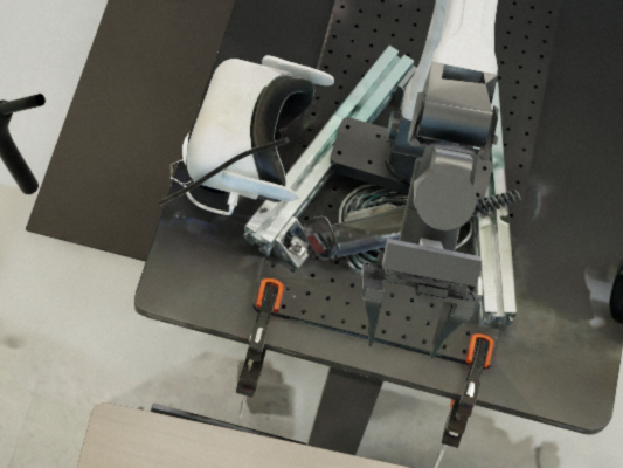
camera-to-surface at (x=506, y=445) minus camera-to-headset at pixel (x=217, y=132) (meters)? Tell me briefly.
The surface at (x=506, y=445) sits 0.80 meters further back.
How far is the surface at (x=546, y=31) from the surface at (x=517, y=211) (meters)? Tell me briefly.
The distance is about 0.29 meters.
Let me check the distance from the headset at pixel (x=217, y=132) to the surface at (x=506, y=445). (Unit: meters) Tell me briefly.
Somewhere around 1.03 meters.
Need depth of the surface at (x=556, y=446) from the camera. (Unit: meters) Tell me briefly.
Close to 2.73 meters.
